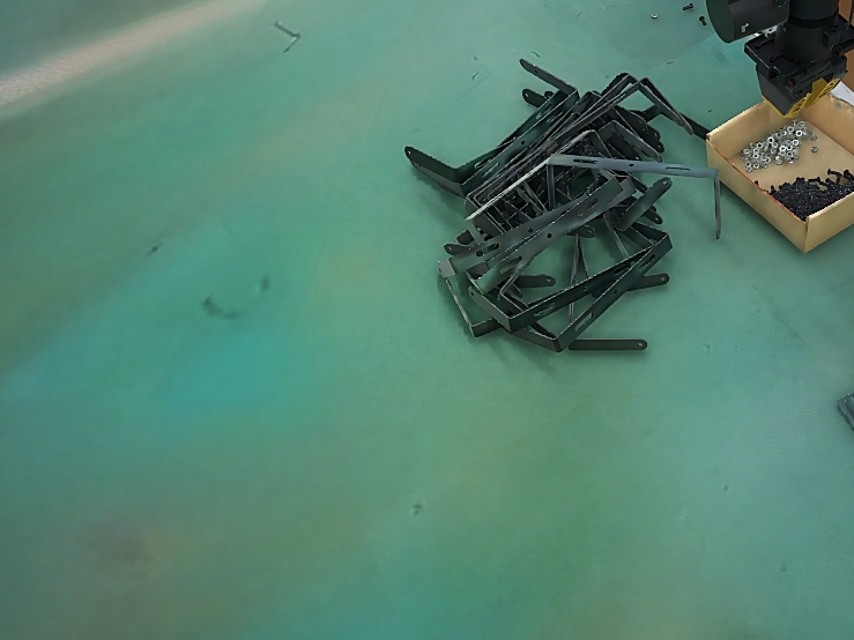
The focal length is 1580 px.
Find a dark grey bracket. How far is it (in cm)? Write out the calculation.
Position in the image: (539, 239)
Edge pixels: (473, 283), (614, 176)
Size in the image = √((614 - 473)² + (283 - 176)²) = 177 px
Actual size ≈ 17.6 cm
Distance from the camera = focal length · actual size / size in the image = 1580 · 17.6 / 177 = 157.1 cm
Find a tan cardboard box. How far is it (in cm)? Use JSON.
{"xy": [846, 133], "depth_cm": 166.9}
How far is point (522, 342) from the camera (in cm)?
157.6
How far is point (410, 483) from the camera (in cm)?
148.5
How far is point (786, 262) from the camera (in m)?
1.594
